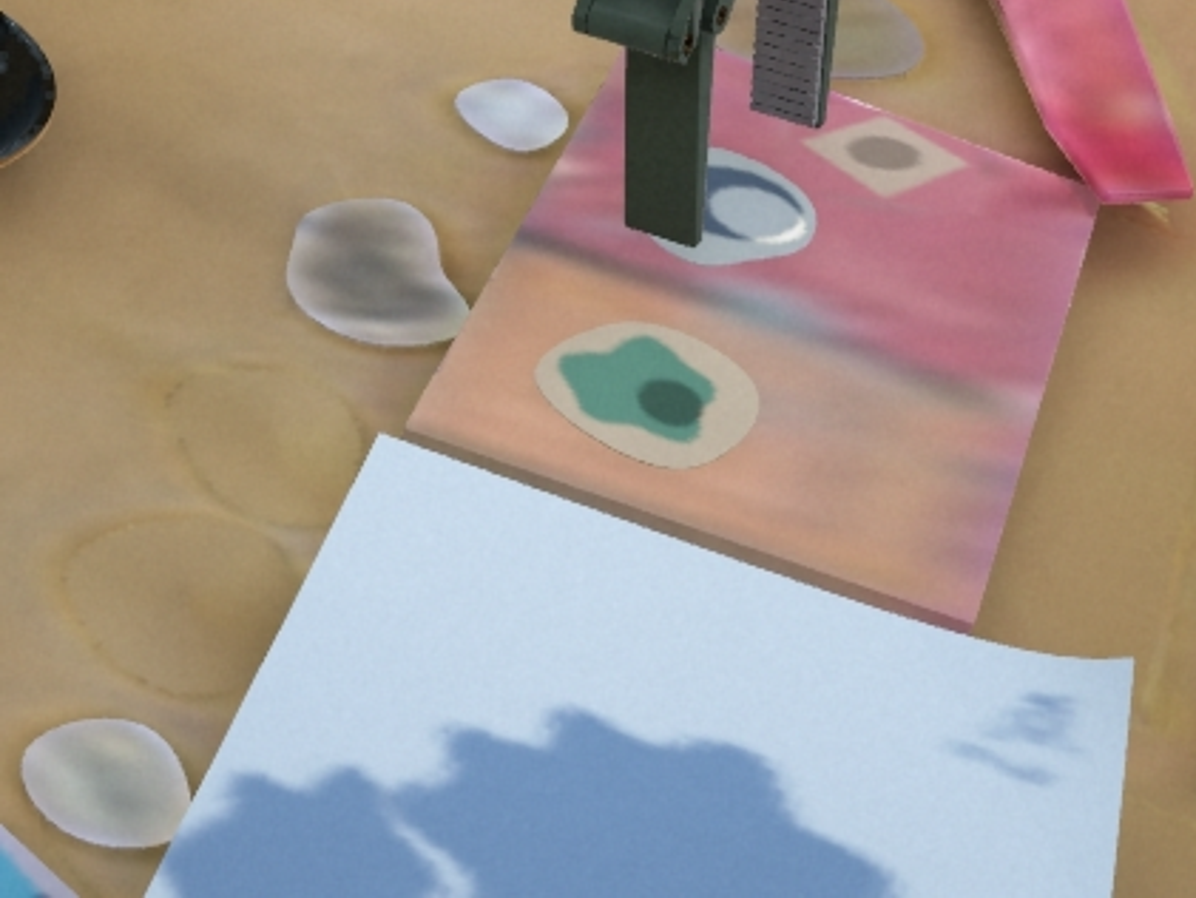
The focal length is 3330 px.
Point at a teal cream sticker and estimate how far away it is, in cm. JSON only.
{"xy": [643, 382], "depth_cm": 93.7}
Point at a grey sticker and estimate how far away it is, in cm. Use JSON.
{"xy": [393, 299], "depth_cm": 96.5}
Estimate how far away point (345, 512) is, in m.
0.84
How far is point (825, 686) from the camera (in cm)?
84.2
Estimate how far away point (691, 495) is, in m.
0.91
